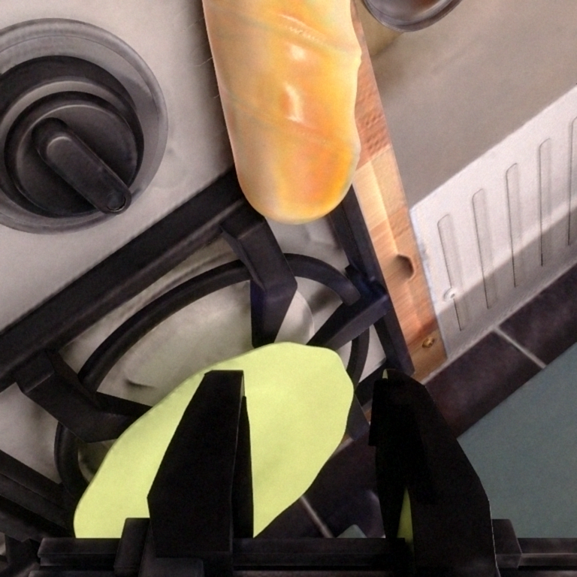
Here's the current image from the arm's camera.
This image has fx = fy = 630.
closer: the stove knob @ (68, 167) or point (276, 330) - the stove knob @ (68, 167)
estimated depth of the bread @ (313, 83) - 0.135 meters
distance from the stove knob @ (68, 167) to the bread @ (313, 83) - 0.054 meters
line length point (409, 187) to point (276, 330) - 0.093 meters
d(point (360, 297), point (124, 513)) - 0.100 meters
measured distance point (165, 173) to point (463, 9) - 0.215 meters
